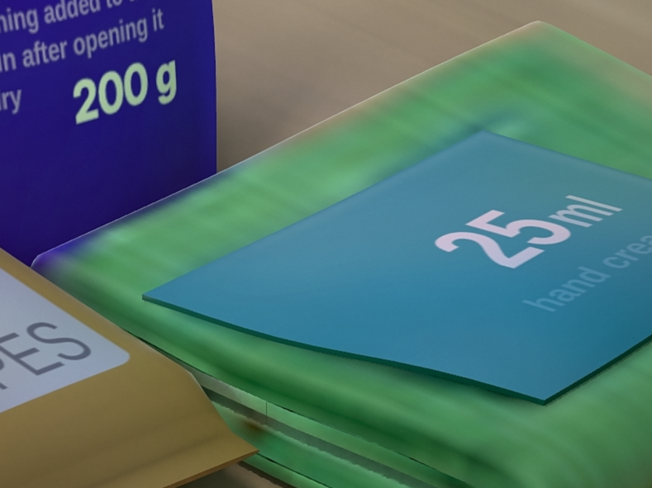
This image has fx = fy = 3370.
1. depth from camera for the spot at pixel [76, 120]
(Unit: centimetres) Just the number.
81.3
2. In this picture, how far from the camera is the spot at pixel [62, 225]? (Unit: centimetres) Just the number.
81.7
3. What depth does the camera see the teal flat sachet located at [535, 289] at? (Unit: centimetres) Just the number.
74.0
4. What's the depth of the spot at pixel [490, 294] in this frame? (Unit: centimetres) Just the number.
73.8
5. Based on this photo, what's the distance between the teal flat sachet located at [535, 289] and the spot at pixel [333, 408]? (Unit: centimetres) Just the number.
5.9
